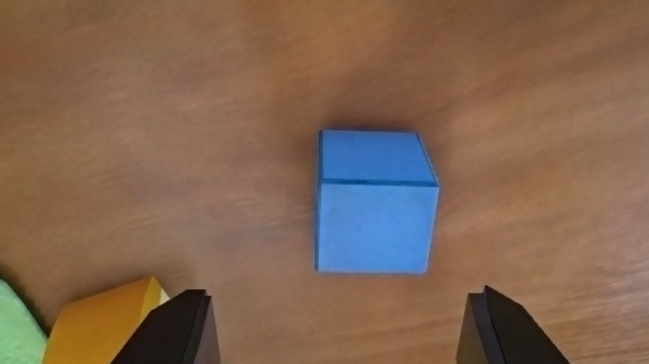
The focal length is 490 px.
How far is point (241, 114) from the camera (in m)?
0.14
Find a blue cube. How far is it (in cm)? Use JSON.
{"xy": [358, 235], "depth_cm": 12.4}
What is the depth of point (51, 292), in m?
0.17
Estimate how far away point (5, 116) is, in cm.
14.0
